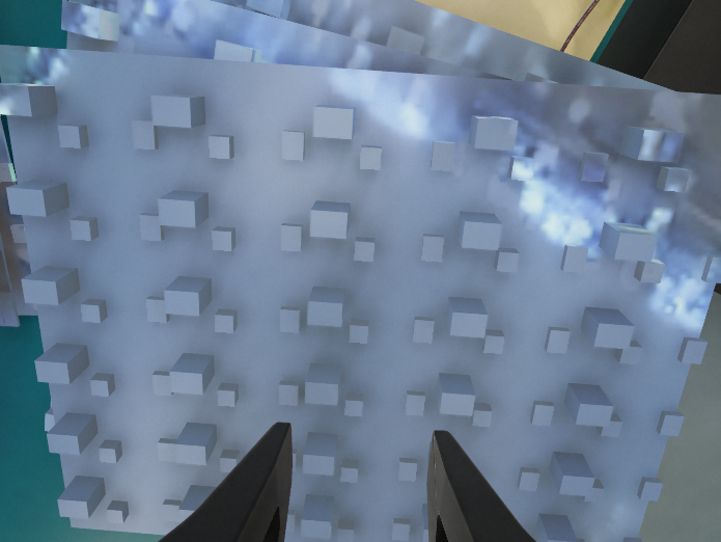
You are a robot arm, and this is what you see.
How far from the spot at column 396, row 536 is the spot at column 250, row 522 in cm? approx. 12.4 cm
From where this photo was taken, how far away is the spot at column 122, row 403 in cm? approx. 17.0 cm
distance the spot at column 122, row 403 and the spot at column 355, row 205
Give it in cm. approx. 9.7 cm
Would the spot at column 396, row 536 be farther from the viewpoint than the spot at column 64, row 202? yes
